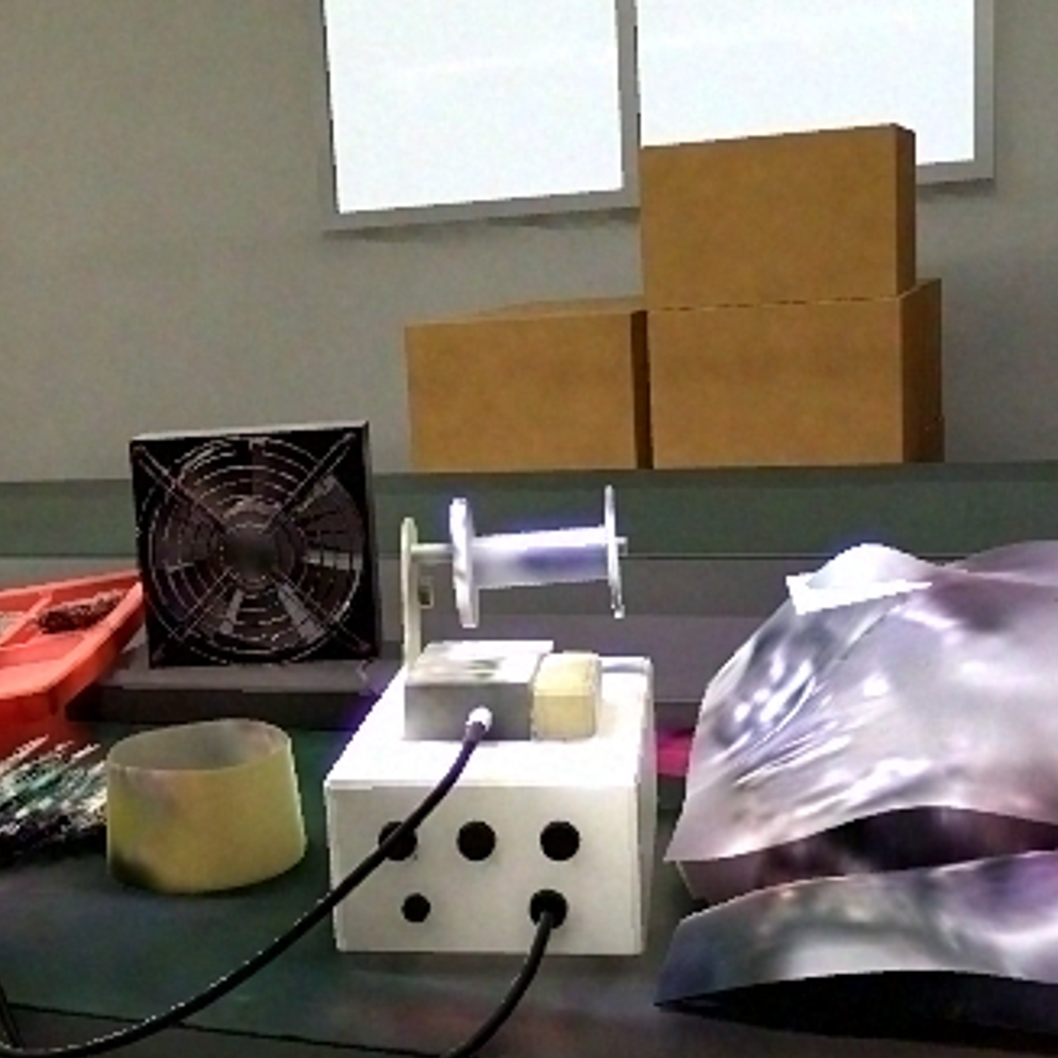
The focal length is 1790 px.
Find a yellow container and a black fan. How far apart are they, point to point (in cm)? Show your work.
Yellow container: pixel (218, 813), depth: about 69.8 cm
Black fan: pixel (221, 503), depth: about 96.7 cm
Gap across the image: about 13.6 cm
Depth gap = 96.7 - 69.8 = 26.9 cm
Total distance = sqrt(gap across the image^2 + depth gap^2) = sqrt(13.6^2 + 26.9^2) = 30.1 cm
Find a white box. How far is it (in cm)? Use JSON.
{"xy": [509, 820], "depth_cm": 60.0}
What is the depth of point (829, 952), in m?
0.55
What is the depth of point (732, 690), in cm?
72.0
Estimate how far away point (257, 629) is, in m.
1.00
